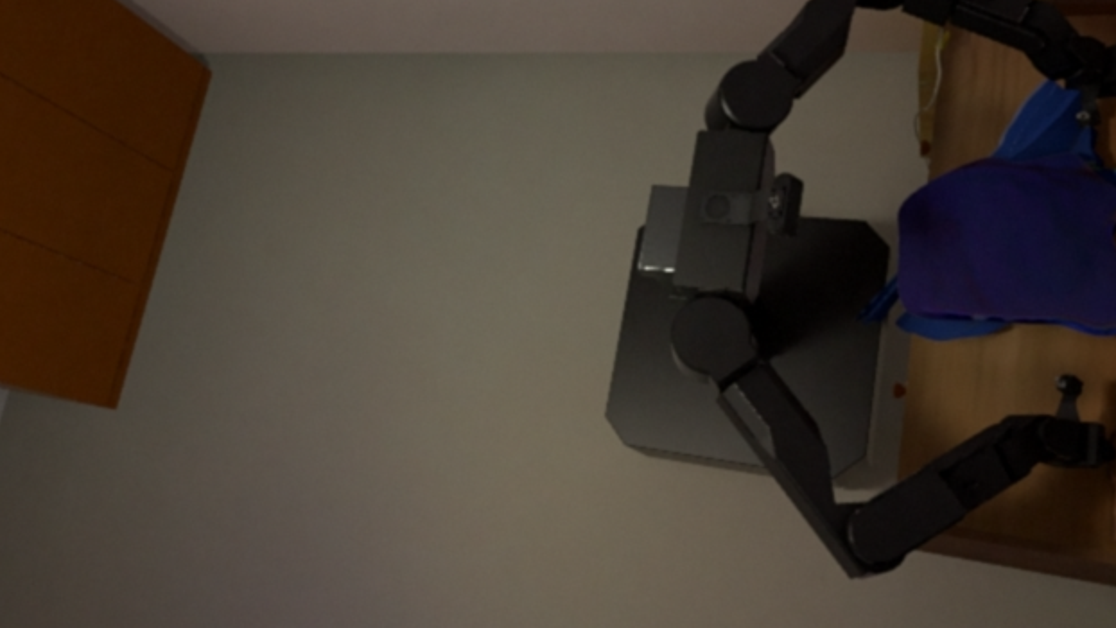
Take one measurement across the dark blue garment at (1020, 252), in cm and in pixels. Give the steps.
Real size ≈ 27.4 cm
Edges: (1020, 161), (1020, 322)
Apparent size = 322 - 161 = 161 px
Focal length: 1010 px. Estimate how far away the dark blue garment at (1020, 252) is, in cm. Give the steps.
Depth = focal length × real size / apparent size = 1010 × 27.4 / 161 = 171.9 cm
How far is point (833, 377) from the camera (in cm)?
228.8
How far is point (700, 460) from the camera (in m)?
2.416
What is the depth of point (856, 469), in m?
2.305
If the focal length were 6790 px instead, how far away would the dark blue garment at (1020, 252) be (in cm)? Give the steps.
Depth = focal length × real size / apparent size = 6790 × 27.4 / 161 = 1155.6 cm
